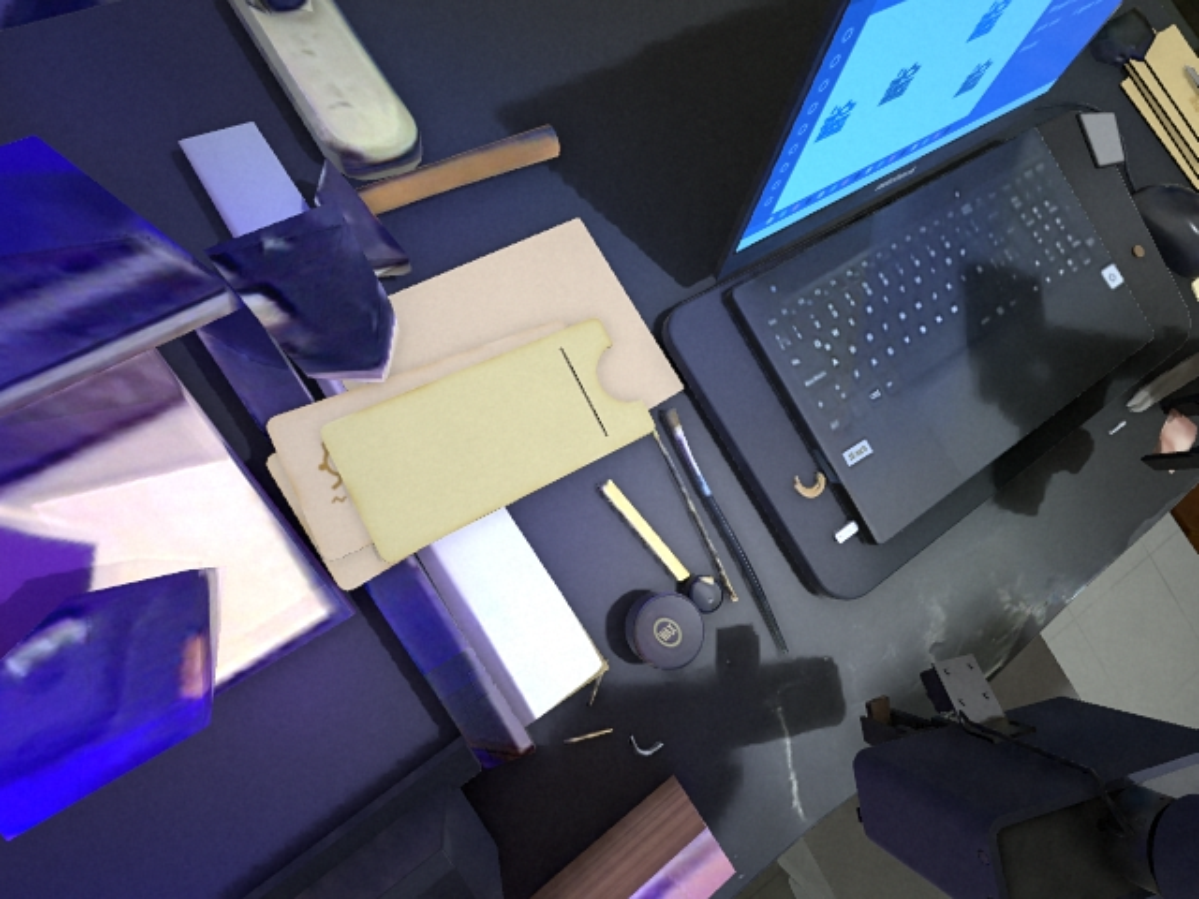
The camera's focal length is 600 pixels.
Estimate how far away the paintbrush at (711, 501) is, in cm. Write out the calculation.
Actual size ≈ 20.7 cm
Opposite edges: (667, 410), (786, 653)
Apparent size = √((786 − 667)² + (653 − 410)²) = 271 px
Distance from the camera = focal length × actual size ÷ apparent size = 600 × 20.7 ÷ 271 = 45.8 cm
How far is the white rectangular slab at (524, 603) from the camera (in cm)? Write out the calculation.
Actual size ≈ 6.7 cm
Opposite edges: (468, 640), (555, 584)
Apparent size = √((555 − 468)² + (640 − 584)²) = 103 px
Distance from the camera = focal length × actual size ÷ apparent size = 600 × 6.7 ÷ 103 = 39.0 cm
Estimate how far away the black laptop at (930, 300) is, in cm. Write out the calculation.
Actual size ≈ 22.7 cm
Opposite edges: (878, 210), (1013, 443)
Apparent size = √((1013 − 878)² + (443 − 210)²) = 269 px
Distance from the camera = focal length × actual size ÷ apparent size = 600 × 22.7 ÷ 269 = 50.6 cm
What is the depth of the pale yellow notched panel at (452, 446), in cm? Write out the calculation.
Actual size ≈ 18.7 cm
Opposite edges: (352, 497), (597, 374)
Apparent size = √((597 − 352)² + (497 − 374)²) = 274 px
Distance from the camera = focal length × actual size ÷ apparent size = 600 × 18.7 ÷ 274 = 40.9 cm
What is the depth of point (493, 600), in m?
0.402
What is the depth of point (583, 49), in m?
0.506
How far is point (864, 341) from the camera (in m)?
0.487
